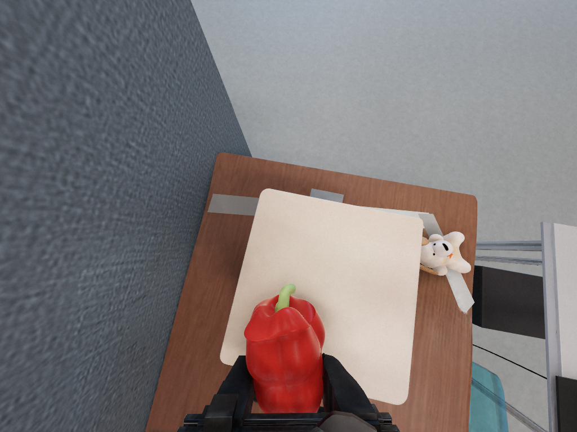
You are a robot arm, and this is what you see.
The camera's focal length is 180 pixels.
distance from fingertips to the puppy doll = 9.5 inches
